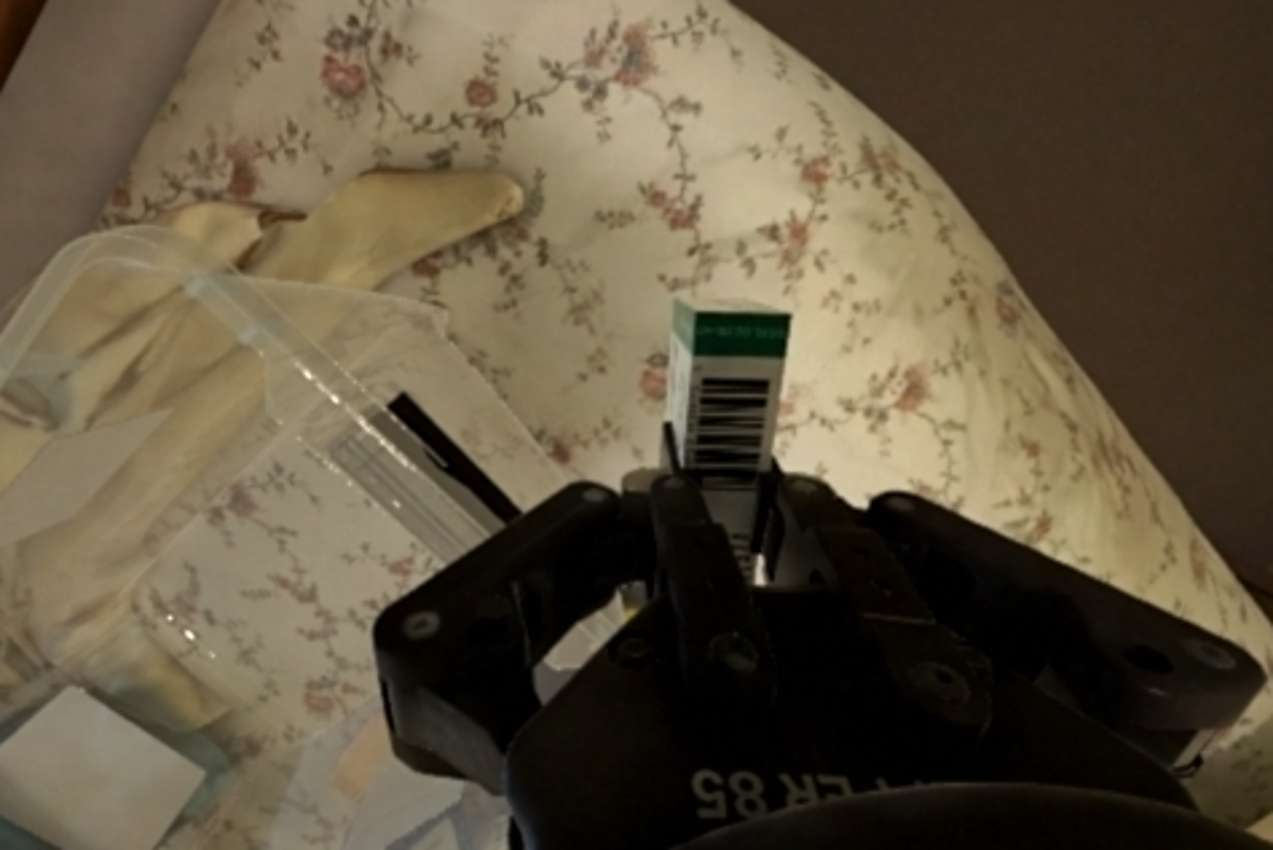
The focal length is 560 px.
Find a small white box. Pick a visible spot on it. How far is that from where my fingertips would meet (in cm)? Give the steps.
Where the fingertips would meet: pixel (708, 454), depth ≈ 17.0 cm
Small white box: pixel (735, 333), depth ≈ 12.5 cm
Forward = object depth - fingertip depth = 12.5 - 17.0 = -4.5 cm
Right of the fingertips ≈ -0.2 cm
Down from the fingertips ≈ -2.7 cm
Total distance = sqrt(forward^2 + right^2 + down^2) = sqrt((-4.5)^2 + (-0.2)^2 + (-2.7)^2) = 5.3 cm
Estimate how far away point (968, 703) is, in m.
0.068
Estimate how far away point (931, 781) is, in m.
0.065
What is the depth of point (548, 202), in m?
0.456
